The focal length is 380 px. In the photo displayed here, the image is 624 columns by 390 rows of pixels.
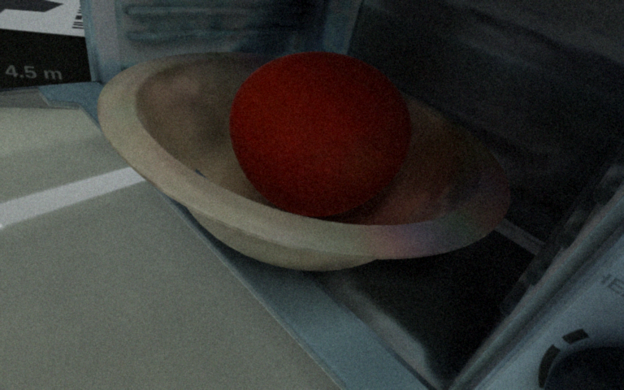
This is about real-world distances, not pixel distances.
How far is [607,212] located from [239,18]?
0.887ft

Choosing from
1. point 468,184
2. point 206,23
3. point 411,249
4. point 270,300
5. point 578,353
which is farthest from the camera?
point 206,23

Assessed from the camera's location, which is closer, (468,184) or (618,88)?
(468,184)

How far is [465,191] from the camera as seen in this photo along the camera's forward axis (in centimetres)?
15.0

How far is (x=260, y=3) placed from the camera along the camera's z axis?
0.287 m

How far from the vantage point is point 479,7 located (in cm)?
22.9

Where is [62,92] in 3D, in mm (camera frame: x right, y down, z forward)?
(-140, -58, 212)

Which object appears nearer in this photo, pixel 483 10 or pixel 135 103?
pixel 135 103

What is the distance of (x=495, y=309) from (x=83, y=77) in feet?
1.001

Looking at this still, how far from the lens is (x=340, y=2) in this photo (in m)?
0.294

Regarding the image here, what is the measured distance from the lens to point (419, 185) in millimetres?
187

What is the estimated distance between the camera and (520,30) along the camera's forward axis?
21.8 cm

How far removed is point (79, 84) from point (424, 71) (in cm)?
22.1

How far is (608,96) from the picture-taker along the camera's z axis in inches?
7.87

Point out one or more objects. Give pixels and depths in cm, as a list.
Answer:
- red ball (334,135): 13.3 cm

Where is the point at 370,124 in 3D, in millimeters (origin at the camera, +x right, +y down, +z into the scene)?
(21, -26, 138)

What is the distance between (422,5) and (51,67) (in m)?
0.261

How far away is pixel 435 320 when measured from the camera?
150 mm
